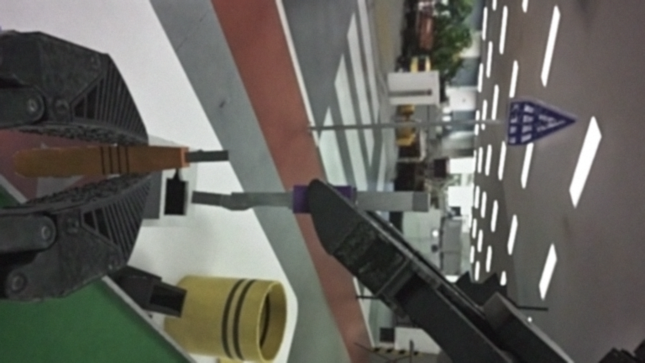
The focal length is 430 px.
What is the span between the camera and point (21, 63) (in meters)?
0.108

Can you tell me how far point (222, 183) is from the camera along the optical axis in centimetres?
56.2

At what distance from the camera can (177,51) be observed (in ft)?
5.990

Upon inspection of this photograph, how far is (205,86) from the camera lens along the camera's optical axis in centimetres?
203.9

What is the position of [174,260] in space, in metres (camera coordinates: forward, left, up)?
(0.462, 0.158, -0.084)

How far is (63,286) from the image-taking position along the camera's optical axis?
120 mm

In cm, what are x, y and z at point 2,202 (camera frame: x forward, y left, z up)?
(20.9, 15.4, -1.0)

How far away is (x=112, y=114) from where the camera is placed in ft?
0.500

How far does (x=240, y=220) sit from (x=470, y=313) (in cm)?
42.6

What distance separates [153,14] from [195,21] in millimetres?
1681

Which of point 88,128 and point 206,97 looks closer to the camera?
point 88,128

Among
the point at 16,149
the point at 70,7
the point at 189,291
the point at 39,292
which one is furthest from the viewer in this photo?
the point at 189,291

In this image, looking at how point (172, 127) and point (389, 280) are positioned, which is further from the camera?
point (172, 127)

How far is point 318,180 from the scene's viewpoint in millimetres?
265

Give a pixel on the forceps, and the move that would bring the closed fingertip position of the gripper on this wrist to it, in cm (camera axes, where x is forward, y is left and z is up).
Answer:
(400, 205), offset (6.8, -13.1, -2.4)

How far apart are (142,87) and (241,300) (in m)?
0.227

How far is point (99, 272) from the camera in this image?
5.45 inches

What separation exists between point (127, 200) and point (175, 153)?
0.034 meters
